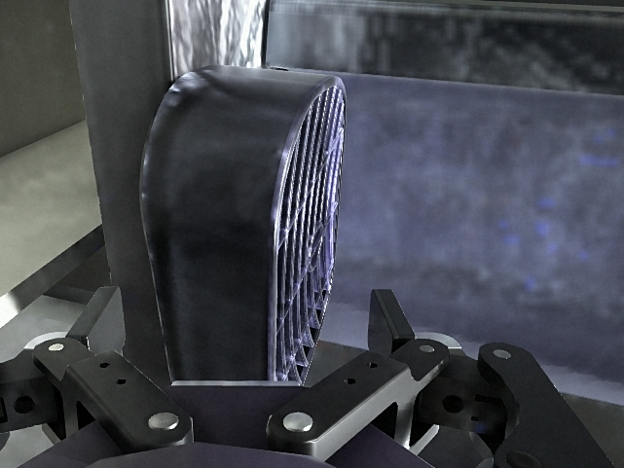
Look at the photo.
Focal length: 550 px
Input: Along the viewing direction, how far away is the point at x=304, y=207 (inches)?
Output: 7.5 in
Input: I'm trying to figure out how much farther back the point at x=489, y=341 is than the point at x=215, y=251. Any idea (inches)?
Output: 5.4 in
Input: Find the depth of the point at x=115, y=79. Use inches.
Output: 7.2 in
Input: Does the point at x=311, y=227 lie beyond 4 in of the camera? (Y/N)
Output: Y
